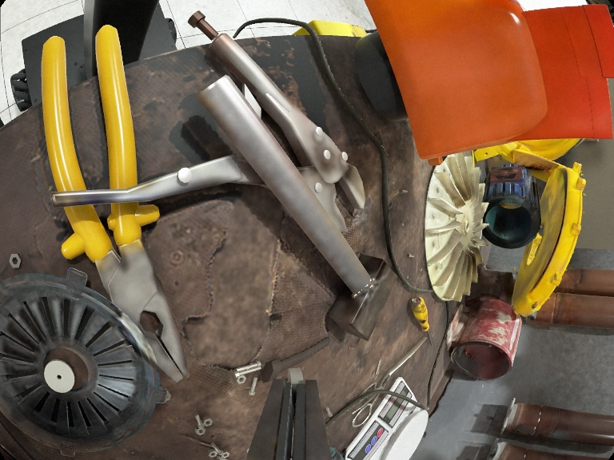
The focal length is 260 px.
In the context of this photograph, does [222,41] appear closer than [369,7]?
Yes

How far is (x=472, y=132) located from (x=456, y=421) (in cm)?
57.3

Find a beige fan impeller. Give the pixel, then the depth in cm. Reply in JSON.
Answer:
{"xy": [455, 262], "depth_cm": 36.6}

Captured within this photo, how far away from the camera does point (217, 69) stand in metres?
0.145

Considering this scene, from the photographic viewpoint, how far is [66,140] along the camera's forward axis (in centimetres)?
8.2

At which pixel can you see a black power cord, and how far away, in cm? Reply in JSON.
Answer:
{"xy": [357, 117], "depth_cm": 23.1}

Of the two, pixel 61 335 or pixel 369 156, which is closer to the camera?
pixel 61 335

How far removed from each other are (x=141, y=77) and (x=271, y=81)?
84 mm

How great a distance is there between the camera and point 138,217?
11.1cm

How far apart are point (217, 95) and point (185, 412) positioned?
19.6 centimetres

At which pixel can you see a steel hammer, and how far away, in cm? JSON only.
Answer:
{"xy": [352, 299], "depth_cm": 21.3}

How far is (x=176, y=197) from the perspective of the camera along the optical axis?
0.136 m

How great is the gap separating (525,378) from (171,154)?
0.738 meters

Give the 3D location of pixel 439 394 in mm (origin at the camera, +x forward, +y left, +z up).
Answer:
(474, -310, -385)

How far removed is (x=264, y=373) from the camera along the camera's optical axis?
172 mm

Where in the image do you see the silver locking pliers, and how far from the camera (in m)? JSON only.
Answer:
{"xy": [287, 115], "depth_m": 0.167}

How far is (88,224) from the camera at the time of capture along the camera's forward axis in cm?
9.2

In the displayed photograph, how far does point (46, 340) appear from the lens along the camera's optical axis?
78 millimetres

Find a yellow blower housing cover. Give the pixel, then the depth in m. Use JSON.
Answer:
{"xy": [565, 220], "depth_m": 0.296}

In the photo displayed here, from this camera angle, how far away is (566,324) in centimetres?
39.5

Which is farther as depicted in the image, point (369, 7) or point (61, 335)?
point (369, 7)

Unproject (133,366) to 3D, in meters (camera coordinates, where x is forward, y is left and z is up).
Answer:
(0.108, 0.096, -0.075)

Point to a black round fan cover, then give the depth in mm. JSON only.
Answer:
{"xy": [24, 319], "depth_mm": 69}
